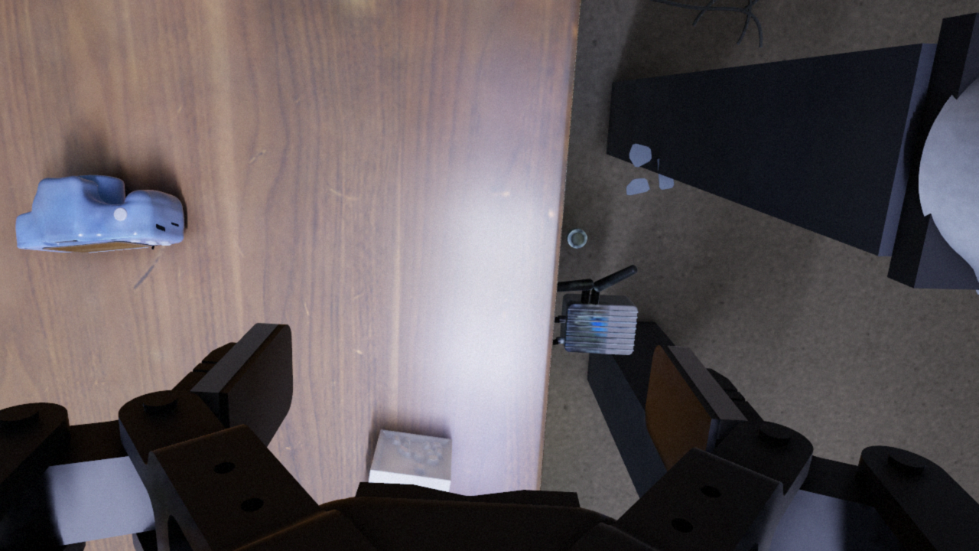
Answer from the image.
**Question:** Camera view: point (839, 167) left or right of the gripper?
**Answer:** Right.

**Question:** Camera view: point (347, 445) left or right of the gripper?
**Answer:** Left.

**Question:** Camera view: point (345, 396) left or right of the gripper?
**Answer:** Left.

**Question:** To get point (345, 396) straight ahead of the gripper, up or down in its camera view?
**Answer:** Down.

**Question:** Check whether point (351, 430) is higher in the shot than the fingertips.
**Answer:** No.

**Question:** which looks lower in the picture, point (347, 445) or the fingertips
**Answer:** Point (347, 445).

